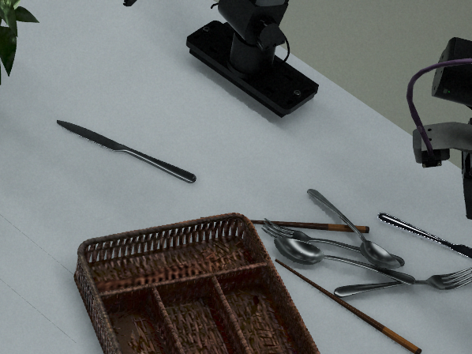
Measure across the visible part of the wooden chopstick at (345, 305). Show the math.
Actual span ≈ 22.7 cm
Edge pixels: (275, 260), (420, 353)
Span in pixels = sqrt((420 - 275)^2 + (353 - 260)^2) = 172 px
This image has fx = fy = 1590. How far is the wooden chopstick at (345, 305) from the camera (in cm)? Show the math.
Depth = focal length * actual span / span in pixels = 1590 * 22.7 / 172 = 209.8 cm
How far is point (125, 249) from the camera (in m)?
2.051
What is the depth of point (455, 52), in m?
1.811
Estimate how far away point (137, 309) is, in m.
2.005
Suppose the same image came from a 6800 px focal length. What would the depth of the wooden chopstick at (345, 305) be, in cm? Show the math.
Depth = focal length * actual span / span in pixels = 6800 * 22.7 / 172 = 897.4 cm
